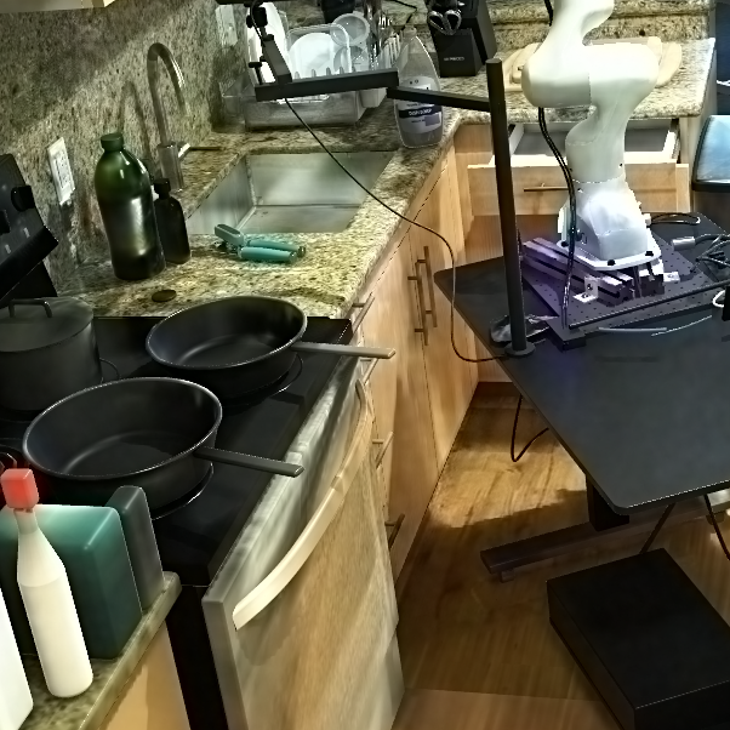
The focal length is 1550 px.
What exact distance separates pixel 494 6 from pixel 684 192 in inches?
30.95

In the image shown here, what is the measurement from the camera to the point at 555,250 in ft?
10.164

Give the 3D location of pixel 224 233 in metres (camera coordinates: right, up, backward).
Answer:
(-0.280, 0.263, -3.117)

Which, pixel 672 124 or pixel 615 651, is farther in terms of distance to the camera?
pixel 672 124

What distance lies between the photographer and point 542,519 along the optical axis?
3669 millimetres

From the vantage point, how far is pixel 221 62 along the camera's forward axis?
390.7 centimetres

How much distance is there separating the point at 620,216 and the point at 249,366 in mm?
866

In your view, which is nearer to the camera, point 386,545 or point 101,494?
point 101,494

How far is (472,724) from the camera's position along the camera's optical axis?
3.058 m

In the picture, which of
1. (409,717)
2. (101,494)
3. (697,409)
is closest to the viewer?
(101,494)

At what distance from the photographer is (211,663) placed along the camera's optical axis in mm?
2213

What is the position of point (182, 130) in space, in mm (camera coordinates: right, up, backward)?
(-430, 553, -3678)

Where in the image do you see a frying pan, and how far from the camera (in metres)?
(167, 416), 2.428 metres

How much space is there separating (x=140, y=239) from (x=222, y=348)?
0.449 m

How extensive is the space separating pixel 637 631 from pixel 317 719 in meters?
0.712

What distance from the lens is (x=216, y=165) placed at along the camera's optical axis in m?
3.625

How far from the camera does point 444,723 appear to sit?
3071 millimetres

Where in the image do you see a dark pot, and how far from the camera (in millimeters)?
(57, 381), 2563 millimeters

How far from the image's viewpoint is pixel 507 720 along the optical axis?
10.019 ft
